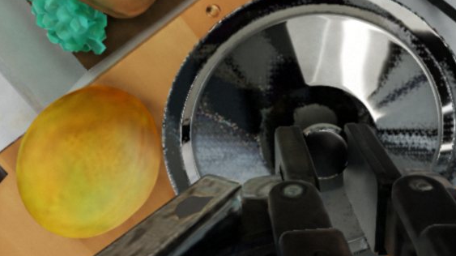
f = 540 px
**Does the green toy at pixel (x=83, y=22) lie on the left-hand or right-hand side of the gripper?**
left

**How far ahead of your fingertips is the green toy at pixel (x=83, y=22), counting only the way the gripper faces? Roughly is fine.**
16 cm

